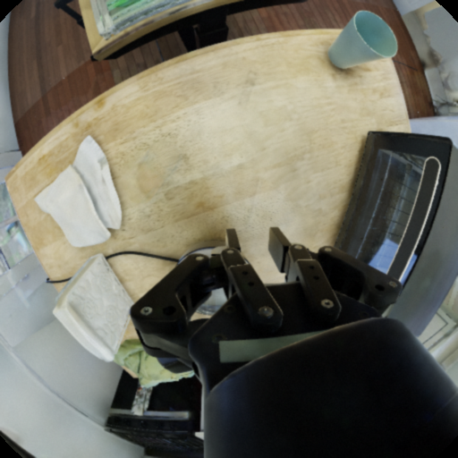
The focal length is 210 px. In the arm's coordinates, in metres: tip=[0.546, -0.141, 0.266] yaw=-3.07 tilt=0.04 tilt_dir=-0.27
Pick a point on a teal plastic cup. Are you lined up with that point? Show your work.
Teal plastic cup: at (362, 46)
Spot straight below the gripper: (234, 190)
Offset right in the image: about 0.187 m
Offset up in the image: about 0.254 m
Image right, in the arm's axes = (cos(yaw), sin(yaw)) = (cos(-3.07), sin(-3.07)) = (-0.997, -0.072)
Image up, in the arm's axes = (-sin(yaw), cos(yaw)) = (0.072, -0.997)
Move = offset right * image right + offset up * image up = 0.187 * (-0.997, -0.072) + 0.254 * (0.072, -0.997) = (-0.168, -0.267) m
Target = tip + move = (0.546, -0.141) + (-0.168, -0.267) = (0.378, -0.408) m
Length of the move = sqrt((-0.168)^2 + (-0.267)^2) = 0.315 m
Lined up (within 0.02 m)? 0.315 >= 0.02, so no
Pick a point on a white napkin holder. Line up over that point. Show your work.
White napkin holder: at (100, 331)
Spot straight below the gripper: (234, 190)
Offset right in the image: about -0.256 m
Offset up in the image: about -0.217 m
Image right, in the arm's axes = (cos(yaw), sin(yaw)) = (cos(-3.07), sin(-3.07)) = (-0.997, -0.072)
Image up, in the arm's axes = (-sin(yaw), cos(yaw)) = (0.072, -0.997)
Move = offset right * image right + offset up * image up = -0.256 * (-0.997, -0.072) + (-0.217) * (0.072, -0.997) = (0.240, 0.235) m
Target = tip + move = (0.546, -0.141) + (0.240, 0.235) = (0.786, 0.094) m
Length of the move = sqrt(0.240^2 + 0.235^2) = 0.336 m
Already lined up (within 0.02 m)? 0.336 >= 0.02, so no
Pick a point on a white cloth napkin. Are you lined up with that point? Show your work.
White cloth napkin: at (73, 192)
Spot straight below the gripper: (234, 190)
Offset right in the image: about -0.316 m
Offset up in the image: about 0.020 m
Image right, in the arm's axes = (cos(yaw), sin(yaw)) = (cos(-3.07), sin(-3.07)) = (-0.997, -0.072)
Image up, in the arm's axes = (-sin(yaw), cos(yaw)) = (0.072, -0.997)
Move = offset right * image right + offset up * image up = -0.316 * (-0.997, -0.072) + 0.020 * (0.072, -0.997) = (0.316, 0.003) m
Target = tip + move = (0.546, -0.141) + (0.316, 0.003) = (0.862, -0.138) m
Length of the move = sqrt(0.316^2 + 0.003^2) = 0.316 m
Lined up (within 0.02 m)? 0.316 >= 0.02, so no
